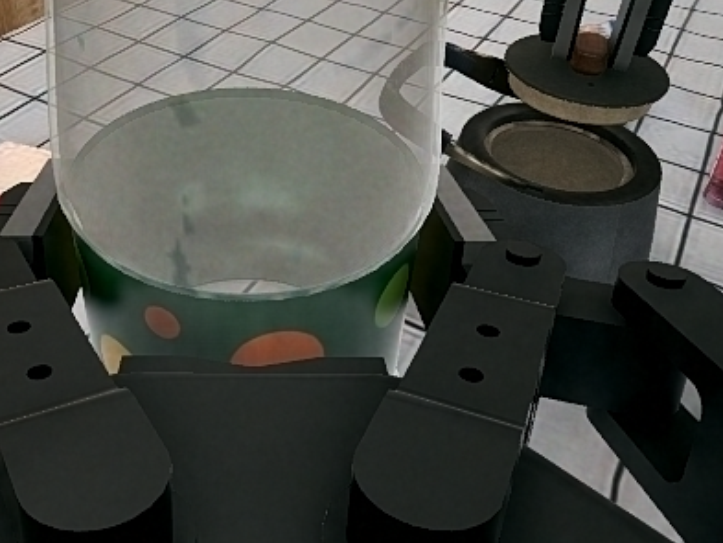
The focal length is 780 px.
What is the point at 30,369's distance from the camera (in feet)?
0.24

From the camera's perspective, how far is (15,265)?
102 millimetres

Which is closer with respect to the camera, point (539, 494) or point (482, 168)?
point (539, 494)

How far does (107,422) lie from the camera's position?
6.6 centimetres

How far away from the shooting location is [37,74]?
0.45 metres

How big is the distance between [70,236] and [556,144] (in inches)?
11.15

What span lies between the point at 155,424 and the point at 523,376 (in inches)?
1.47

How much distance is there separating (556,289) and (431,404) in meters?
0.04

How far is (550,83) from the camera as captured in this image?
0.945ft

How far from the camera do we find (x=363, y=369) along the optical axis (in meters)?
0.09

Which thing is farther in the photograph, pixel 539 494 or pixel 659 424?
pixel 659 424

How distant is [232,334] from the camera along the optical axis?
11.5 cm

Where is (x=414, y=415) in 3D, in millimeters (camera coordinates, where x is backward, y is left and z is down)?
(-71, -4, 12)

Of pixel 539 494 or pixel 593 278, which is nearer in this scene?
pixel 539 494

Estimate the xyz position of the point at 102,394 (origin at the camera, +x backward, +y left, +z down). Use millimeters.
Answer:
(-70, 24, 11)

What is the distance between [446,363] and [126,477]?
0.04m

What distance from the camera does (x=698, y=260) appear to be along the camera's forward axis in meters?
0.38
